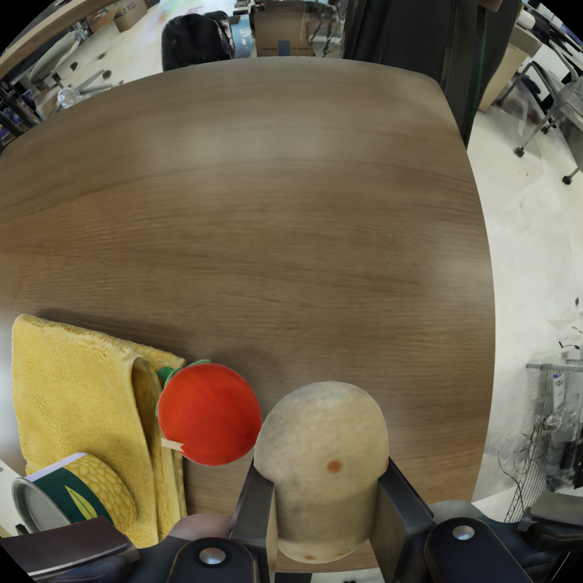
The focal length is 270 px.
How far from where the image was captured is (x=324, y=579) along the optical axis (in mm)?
652

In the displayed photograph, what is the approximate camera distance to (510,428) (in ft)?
2.49

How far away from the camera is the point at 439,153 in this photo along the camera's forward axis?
16.7cm

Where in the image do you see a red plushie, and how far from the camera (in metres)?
(224, 402), 0.102 metres

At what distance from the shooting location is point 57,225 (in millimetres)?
165

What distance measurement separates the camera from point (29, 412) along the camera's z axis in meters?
0.11

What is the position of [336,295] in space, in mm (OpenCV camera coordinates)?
(26, 2, 150)

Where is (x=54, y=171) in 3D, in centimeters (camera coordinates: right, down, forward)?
(-24.7, -12.7, 17.8)

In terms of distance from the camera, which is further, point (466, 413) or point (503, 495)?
point (503, 495)

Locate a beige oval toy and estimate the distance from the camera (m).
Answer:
(312, 461), 0.049 m

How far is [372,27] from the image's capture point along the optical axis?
51.5 cm

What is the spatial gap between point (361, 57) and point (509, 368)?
1.32 meters

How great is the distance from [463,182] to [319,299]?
0.484 feet

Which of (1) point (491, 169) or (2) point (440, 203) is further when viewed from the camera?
(1) point (491, 169)

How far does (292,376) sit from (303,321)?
31mm

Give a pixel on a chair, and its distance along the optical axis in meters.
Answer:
(521,151), 0.947 meters

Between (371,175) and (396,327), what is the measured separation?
4.02 inches

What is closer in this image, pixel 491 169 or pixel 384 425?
pixel 384 425

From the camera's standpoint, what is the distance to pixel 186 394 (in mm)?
99

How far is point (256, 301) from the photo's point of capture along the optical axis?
0.493 feet
